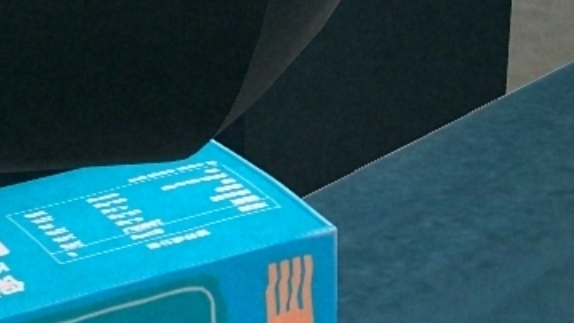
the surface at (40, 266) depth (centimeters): 67.5
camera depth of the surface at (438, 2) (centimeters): 124.8
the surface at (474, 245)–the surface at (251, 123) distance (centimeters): 18.7
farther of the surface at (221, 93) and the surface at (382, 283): surface at (382, 283)
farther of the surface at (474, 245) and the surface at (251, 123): surface at (251, 123)
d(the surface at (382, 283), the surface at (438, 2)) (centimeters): 26.3
